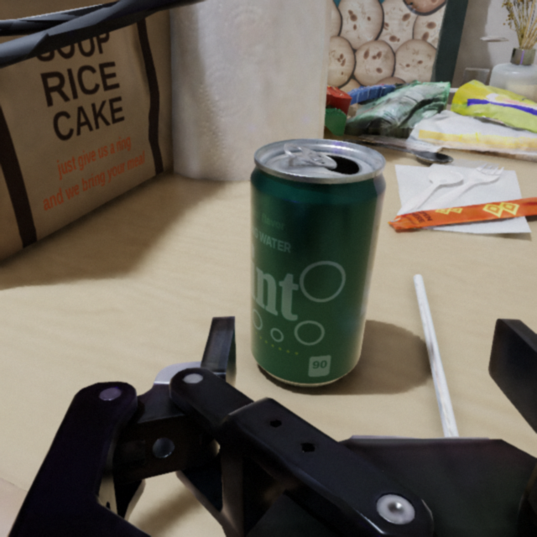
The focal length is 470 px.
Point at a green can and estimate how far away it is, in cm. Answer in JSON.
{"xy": [308, 262], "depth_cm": 18.7}
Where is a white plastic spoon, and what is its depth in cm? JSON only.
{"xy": [407, 209], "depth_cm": 41.2}
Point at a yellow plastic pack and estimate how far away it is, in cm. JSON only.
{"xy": [514, 109], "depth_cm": 59.2}
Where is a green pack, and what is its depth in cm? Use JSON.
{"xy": [425, 96], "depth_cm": 64.2}
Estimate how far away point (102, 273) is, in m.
0.315
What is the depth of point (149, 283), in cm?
30.5
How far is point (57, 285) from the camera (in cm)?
30.0
